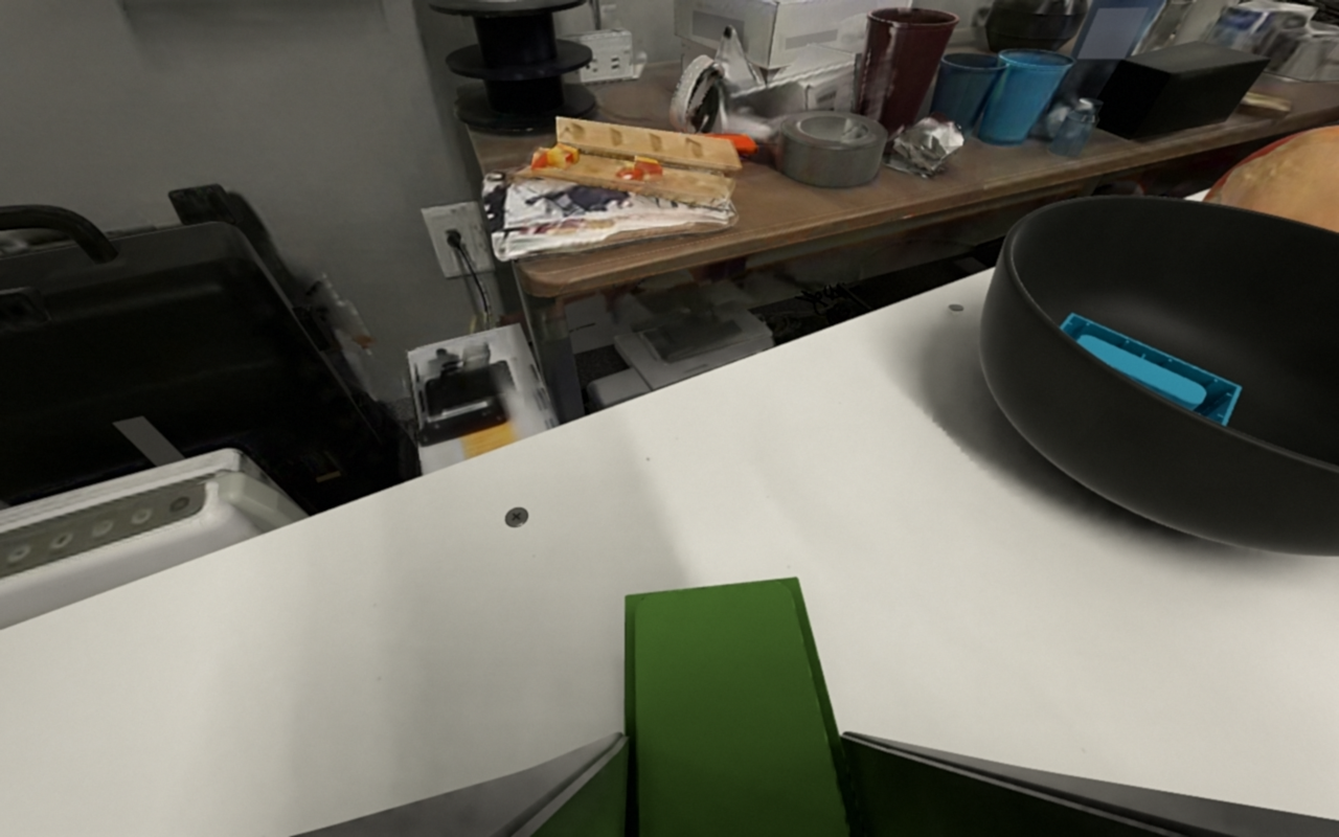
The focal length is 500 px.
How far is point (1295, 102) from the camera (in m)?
0.743
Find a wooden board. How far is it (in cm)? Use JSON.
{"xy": [702, 184], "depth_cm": 49.9}
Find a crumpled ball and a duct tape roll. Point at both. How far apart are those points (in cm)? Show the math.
Crumpled ball: at (918, 148), depth ≈ 55.2 cm
Duct tape roll: at (845, 135), depth ≈ 59.2 cm
Gap across the image ≈ 7.6 cm
Depth gap = 59.2 - 55.2 = 4.0 cm
Total distance = √(gap across the image² + depth gap²) = √(7.6² + 4.0²) = 8.6 cm
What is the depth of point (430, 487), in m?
0.202
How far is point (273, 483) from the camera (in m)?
0.755
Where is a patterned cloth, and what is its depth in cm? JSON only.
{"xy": [596, 223], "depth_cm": 46.1}
